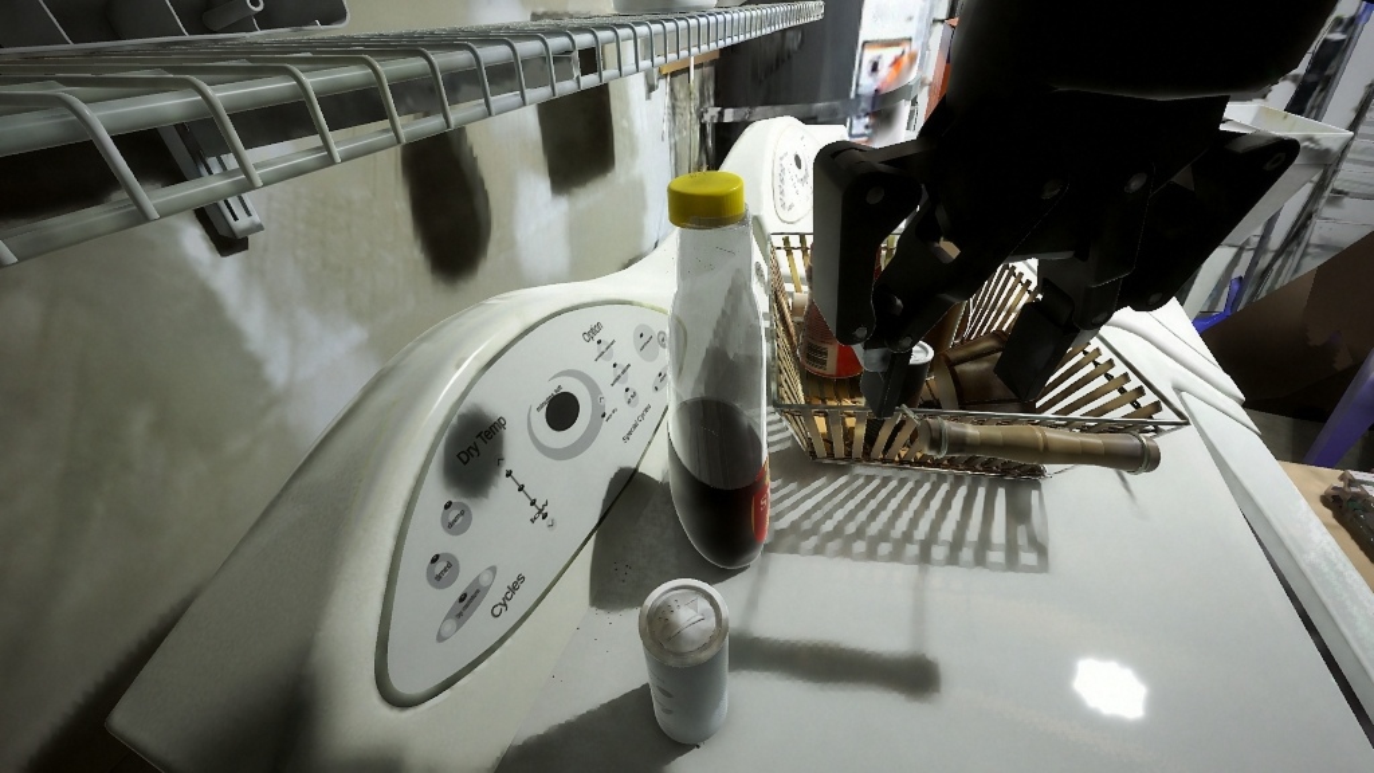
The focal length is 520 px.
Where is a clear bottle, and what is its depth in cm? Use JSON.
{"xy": [719, 326], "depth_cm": 26.6}
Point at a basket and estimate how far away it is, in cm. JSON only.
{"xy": [1088, 443], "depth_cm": 25.9}
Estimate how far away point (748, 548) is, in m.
0.340
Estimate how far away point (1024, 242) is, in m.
0.160
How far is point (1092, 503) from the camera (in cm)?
39.2
